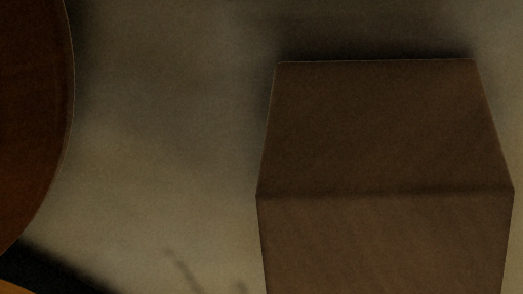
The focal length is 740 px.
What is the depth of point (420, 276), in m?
0.090
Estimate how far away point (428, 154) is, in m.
0.088
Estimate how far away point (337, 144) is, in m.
0.090
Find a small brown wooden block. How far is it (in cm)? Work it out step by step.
Pixel: (390, 240)
Edge pixels: (257, 211), (512, 206)
Span in pixels = sqrt((512 - 257)^2 + (211 - 206)^2) = 255 px
True span: about 2.9 cm
Distance from the camera = focal length * true span / span in pixels = 740 * 2.9 / 255 = 8.4 cm
